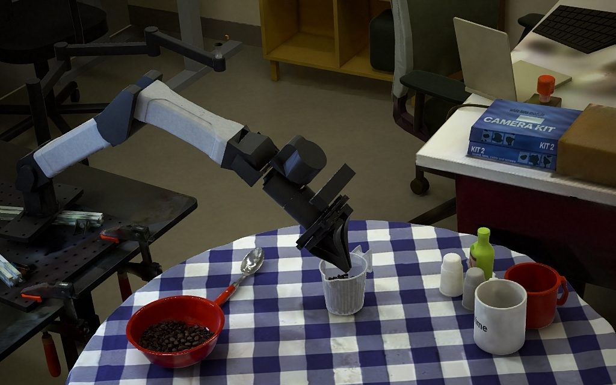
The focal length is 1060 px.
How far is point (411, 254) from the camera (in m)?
1.997
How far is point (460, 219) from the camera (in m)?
2.361
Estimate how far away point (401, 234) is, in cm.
205.7
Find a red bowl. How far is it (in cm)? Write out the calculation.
Location: (200, 311)
Edges: (125, 331), (220, 331)
Span in pixels = 220 − 125 = 95 px
Physical span ≈ 15.9 cm
Depth = focal length × physical span / span in pixels = 1060 × 15.9 / 95 = 177.4 cm
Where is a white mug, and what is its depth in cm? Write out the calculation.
Location: (508, 300)
Edges: (499, 354), (501, 279)
Span in pixels = √((501 − 499)² + (354 − 279)²) = 75 px
Physical span ≈ 12.4 cm
Depth = focal length × physical span / span in pixels = 1060 × 12.4 / 75 = 175.3 cm
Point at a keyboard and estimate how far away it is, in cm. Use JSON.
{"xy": [591, 27], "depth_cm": 283.7}
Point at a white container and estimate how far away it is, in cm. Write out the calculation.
Location: (448, 289)
Edges: (451, 253), (451, 297)
Span in pixels = 297 − 253 = 44 px
Physical span ≈ 7.8 cm
Depth = focal length × physical span / span in pixels = 1060 × 7.8 / 44 = 187.9 cm
